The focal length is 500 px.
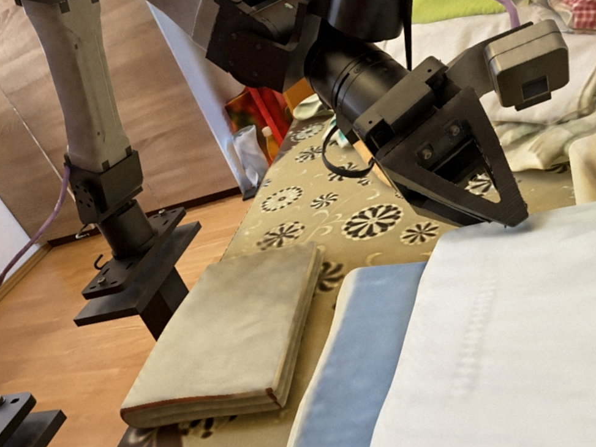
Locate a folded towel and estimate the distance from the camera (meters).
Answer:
[252,296], 0.465 meters

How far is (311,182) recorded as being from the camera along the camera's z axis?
2.410 ft

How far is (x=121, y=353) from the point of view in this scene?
1416 mm

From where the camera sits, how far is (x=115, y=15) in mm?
1729

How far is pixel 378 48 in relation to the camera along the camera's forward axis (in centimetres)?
36.9

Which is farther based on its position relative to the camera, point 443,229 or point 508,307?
point 443,229

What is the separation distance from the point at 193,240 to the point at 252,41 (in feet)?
5.189

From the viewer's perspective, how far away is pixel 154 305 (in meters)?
0.703

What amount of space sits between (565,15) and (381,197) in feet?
0.937

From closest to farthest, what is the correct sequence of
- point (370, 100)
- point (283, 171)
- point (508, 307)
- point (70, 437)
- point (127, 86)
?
point (508, 307)
point (370, 100)
point (283, 171)
point (70, 437)
point (127, 86)

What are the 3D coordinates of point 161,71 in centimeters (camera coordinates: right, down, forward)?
(-50.6, -56.1, 181.6)

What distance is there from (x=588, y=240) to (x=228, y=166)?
181.3 centimetres

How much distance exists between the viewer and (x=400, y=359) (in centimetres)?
21.6

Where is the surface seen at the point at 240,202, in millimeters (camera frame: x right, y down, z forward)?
(-237, -85, 2032)

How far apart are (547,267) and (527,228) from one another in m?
0.052

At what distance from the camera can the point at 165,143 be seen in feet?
6.514

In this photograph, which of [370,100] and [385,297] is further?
[370,100]

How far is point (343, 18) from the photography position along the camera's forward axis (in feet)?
1.115

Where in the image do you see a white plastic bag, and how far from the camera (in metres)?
(249, 156), 1.989 metres
